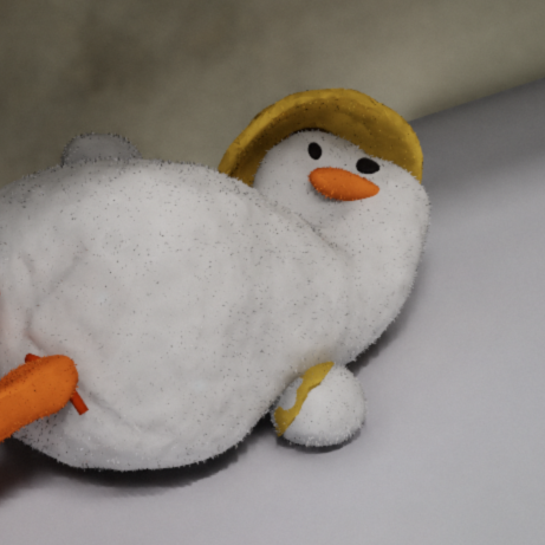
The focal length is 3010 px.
[request] Please report the distance between the lens and the white plush duck at (226, 312). Give it in millimeters.
[reply] 678
[request] I want to know how far the point at (180, 322) is from the camera. Give it in millimeters.
[reply] 672
[request] Is distance camera to the point at (53, 495) smaller than 400 mm? Yes or no?
[reply] no
[request] Guess how far the point at (254, 98) is from the lens. Give it in millimeters.
[reply] 810
[request] what is distance of the point at (49, 128) to the camera
Give it in millimeters.
[reply] 780
[request] Say how far the white plush duck at (226, 312) is from the point at (384, 63). Give it in millimeters.
[reply] 168
